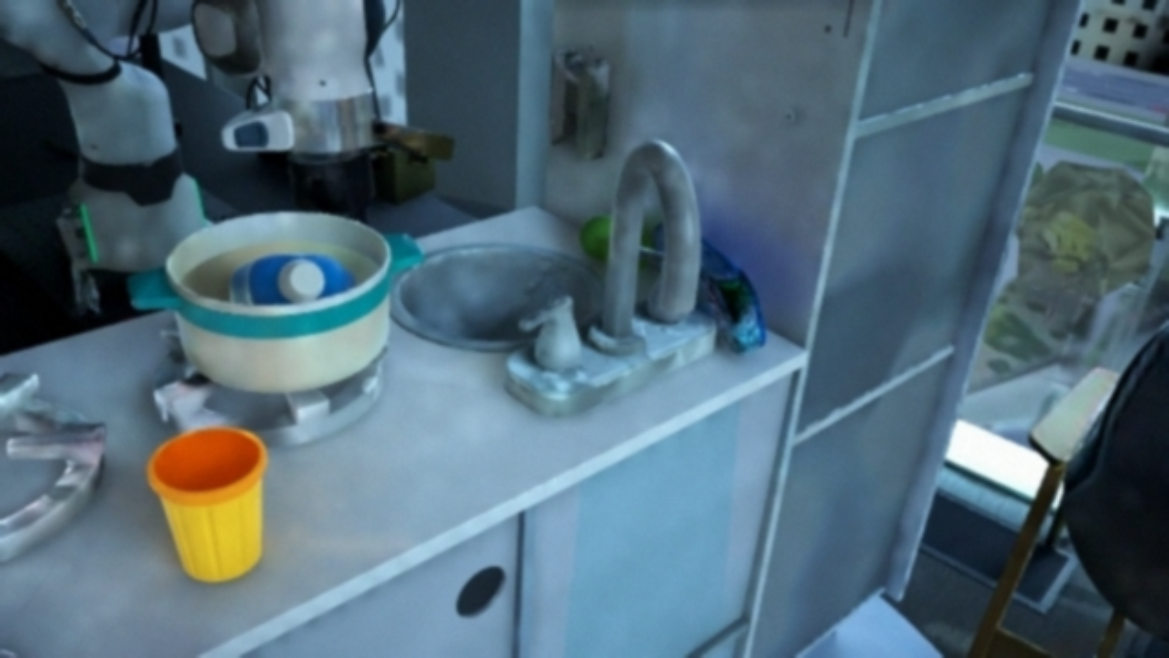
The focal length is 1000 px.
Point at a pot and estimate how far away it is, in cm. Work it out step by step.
Location: (271, 355)
Endpoints: (131, 302), (389, 302)
Size in the image = 389 - 131 = 258 px
Physical size ≈ 13.5 cm
Depth = focal length * physical size / size in the image = 1000 * 13.5 / 258 = 52.3 cm
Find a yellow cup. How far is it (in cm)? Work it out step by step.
Location: (209, 521)
Endpoints: (207, 427), (207, 580)
Size in the image = 580 - 427 = 153 px
Physical size ≈ 7.1 cm
Depth = focal length * physical size / size in the image = 1000 * 7.1 / 153 = 46.4 cm
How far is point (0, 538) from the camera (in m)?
0.468
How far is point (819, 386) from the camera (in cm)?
74.5
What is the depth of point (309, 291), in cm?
51.6
